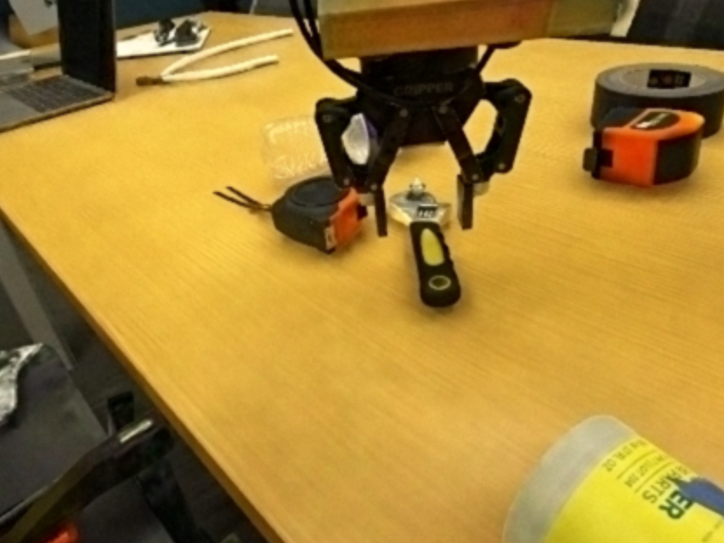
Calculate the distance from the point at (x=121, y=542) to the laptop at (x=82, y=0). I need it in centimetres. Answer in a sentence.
Measured point to point, the point at (x=121, y=542) and the laptop at (x=82, y=0) are 100.1cm apart.

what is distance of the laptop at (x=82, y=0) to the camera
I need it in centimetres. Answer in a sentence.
The laptop at (x=82, y=0) lies at roughly 94.8cm from the camera.

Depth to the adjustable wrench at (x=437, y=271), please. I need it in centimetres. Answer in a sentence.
From where the picture was taken, the adjustable wrench at (x=437, y=271) is about 36.9cm away.

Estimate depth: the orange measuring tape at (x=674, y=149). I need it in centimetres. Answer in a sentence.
From where the picture was taken, the orange measuring tape at (x=674, y=149) is about 44.9cm away.

